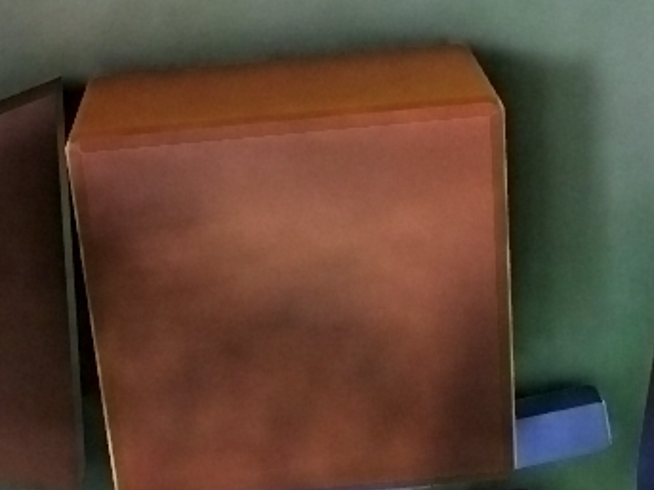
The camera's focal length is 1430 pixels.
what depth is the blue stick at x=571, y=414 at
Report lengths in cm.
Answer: 10.3 cm
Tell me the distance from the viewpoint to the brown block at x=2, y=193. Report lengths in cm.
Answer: 9.3 cm
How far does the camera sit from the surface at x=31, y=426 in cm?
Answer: 9.9 cm
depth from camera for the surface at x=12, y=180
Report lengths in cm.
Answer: 9.2 cm
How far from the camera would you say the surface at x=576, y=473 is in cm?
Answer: 10.8 cm
